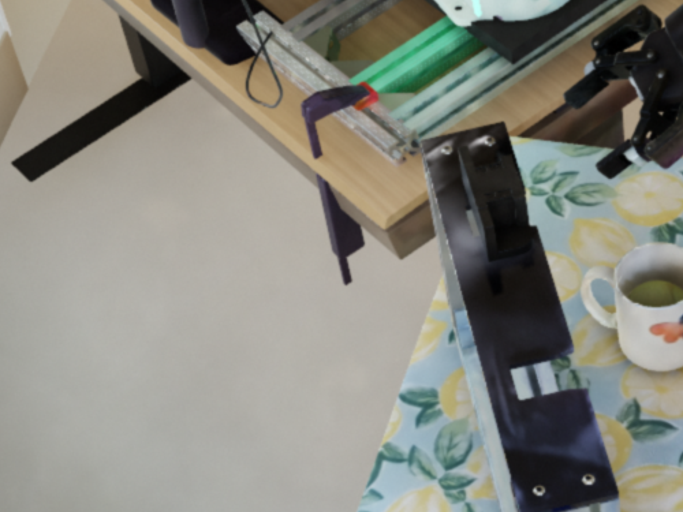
Distance between pixel (221, 268) and the white floral mug at pixel (659, 351) please
(Unit: meters) roughly 1.31 m
Give the 3D distance separating pixel (327, 415) and pixel (3, 346). (Unit: meters) roughly 0.52 m
Depth of pixel (327, 415) from the viewer (meters)? roughly 3.07 m
need distance pixel (295, 329) to pixel (618, 247)
(Unit: meters) roughly 1.04 m
What's the spatial distance between pixel (471, 350) and pixel (629, 153) (meters)? roughly 0.34 m
What depth would a depth sensor at the camera report for the white floral mug at pixel (659, 351) (meters)? roughly 2.07 m
Compute the depth of pixel (221, 268) in camera coordinates. (Unit: meters) roughly 3.28 m
